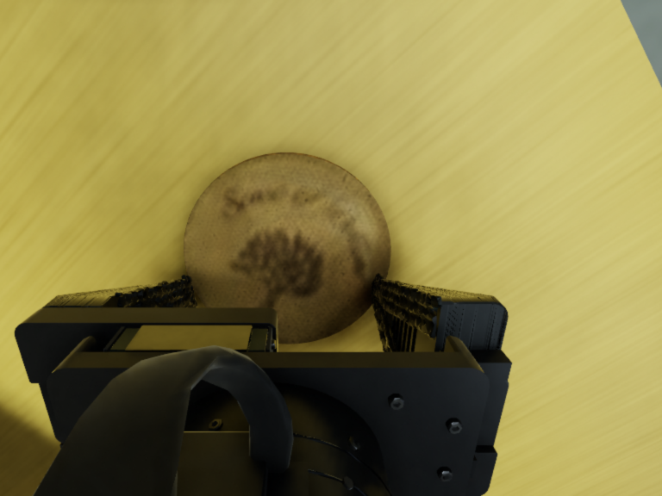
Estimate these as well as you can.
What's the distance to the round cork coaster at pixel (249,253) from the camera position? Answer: 17.8 centimeters
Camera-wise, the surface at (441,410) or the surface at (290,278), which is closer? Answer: The surface at (441,410)
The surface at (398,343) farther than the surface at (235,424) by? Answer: 8.8 centimeters
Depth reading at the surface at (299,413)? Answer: 7.7 centimeters
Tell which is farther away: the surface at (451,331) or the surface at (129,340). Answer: The surface at (451,331)
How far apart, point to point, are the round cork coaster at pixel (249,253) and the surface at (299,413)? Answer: 11.1 centimeters
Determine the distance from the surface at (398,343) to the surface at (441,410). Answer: 7.0 centimeters
